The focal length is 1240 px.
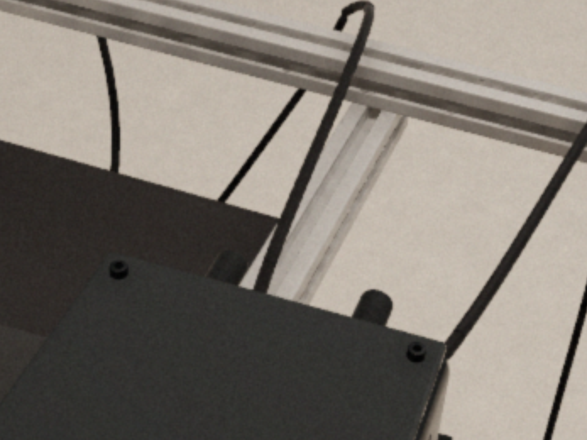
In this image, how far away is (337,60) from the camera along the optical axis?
500 mm

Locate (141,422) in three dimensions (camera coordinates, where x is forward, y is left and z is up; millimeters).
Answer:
(266, 32, -43)

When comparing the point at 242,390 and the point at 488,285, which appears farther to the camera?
the point at 488,285

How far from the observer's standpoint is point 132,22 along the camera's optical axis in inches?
21.17

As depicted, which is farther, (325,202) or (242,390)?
(325,202)

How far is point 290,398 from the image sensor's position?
27.3 cm

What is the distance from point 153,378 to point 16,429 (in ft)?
0.100

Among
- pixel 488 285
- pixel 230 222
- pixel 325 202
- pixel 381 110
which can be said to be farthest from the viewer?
pixel 230 222

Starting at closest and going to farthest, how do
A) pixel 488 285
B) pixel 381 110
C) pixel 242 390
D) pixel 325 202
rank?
pixel 242 390 < pixel 488 285 < pixel 325 202 < pixel 381 110

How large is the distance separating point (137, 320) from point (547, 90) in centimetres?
25.2

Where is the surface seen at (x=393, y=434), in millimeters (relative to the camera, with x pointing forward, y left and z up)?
(266, -22, -46)

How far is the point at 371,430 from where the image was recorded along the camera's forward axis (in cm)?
26.7

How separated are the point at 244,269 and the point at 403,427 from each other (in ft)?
0.250

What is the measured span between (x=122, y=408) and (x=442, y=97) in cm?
25.8

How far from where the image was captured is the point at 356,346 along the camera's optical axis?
0.936 feet

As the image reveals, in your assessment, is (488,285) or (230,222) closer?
(488,285)

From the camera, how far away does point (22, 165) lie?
0.574 m

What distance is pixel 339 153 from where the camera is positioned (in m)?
0.488

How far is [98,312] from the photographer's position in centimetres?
29.1

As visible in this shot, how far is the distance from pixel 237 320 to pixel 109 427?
4.1 centimetres

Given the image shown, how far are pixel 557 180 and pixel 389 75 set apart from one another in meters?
0.114

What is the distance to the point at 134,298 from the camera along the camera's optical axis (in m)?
0.294

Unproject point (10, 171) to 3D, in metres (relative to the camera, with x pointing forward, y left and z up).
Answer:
(0.571, 0.126, 0.022)
